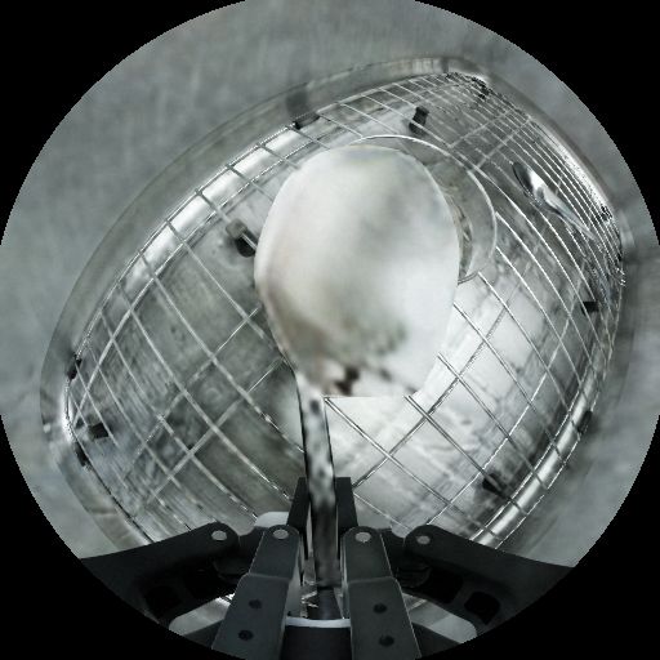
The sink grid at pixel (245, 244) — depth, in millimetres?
I'd say 122 mm.
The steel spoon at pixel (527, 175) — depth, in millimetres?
I'd say 116 mm.
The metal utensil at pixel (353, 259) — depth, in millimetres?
I'd say 95 mm.
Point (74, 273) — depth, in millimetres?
I'd say 82 mm.
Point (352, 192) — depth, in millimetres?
I'd say 94 mm.
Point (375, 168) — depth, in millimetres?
I'd say 91 mm.
